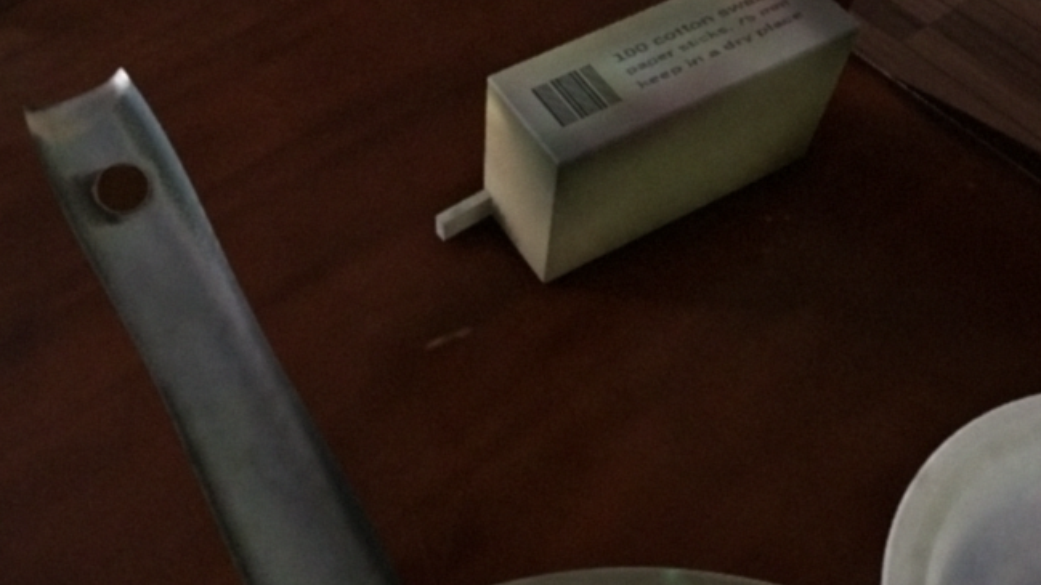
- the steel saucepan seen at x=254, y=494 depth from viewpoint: 19 cm
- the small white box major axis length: 13 cm
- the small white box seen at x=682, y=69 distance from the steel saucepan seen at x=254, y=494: 17 cm
